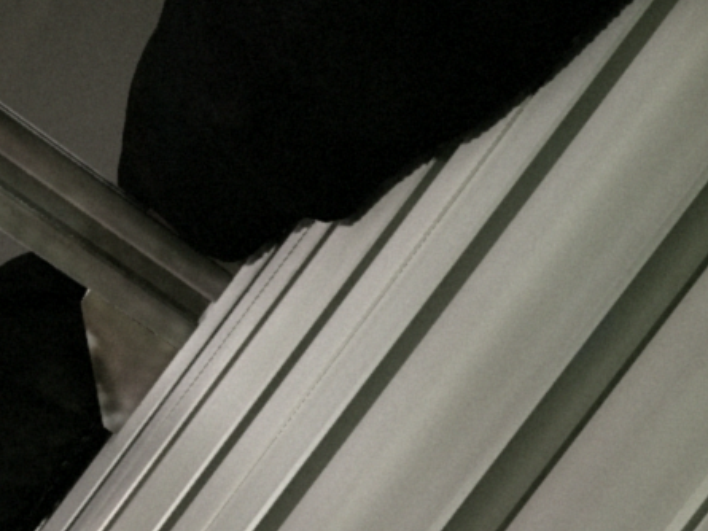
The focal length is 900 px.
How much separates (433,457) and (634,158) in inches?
1.60

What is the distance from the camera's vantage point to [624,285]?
0.088 meters

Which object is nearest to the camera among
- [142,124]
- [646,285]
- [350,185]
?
[646,285]

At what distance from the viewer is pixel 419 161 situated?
18.3cm

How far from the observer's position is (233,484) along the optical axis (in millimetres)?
150

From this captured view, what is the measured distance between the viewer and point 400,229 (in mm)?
163

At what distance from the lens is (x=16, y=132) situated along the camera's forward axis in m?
0.266

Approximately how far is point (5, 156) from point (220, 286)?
75mm

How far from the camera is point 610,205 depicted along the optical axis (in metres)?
0.100

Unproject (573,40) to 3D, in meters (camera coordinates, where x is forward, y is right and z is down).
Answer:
(0.150, 0.036, -0.037)

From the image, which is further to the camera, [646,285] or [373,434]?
[373,434]

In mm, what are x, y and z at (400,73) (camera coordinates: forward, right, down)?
(147, 7, -31)

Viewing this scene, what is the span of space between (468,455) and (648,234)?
2.8 cm

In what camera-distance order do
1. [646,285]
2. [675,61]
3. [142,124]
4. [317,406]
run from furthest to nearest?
[142,124] > [317,406] > [675,61] > [646,285]

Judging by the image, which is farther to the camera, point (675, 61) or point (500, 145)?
point (500, 145)

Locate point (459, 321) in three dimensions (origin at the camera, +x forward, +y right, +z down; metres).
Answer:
(0.114, 0.013, 0.007)

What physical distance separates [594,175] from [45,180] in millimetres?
202

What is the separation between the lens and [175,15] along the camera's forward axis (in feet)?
0.655

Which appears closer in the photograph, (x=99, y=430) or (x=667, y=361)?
(x=667, y=361)

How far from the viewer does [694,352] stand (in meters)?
0.072

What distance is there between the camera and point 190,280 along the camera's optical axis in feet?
0.927

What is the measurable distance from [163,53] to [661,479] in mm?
173

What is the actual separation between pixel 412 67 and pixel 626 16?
3.3 centimetres
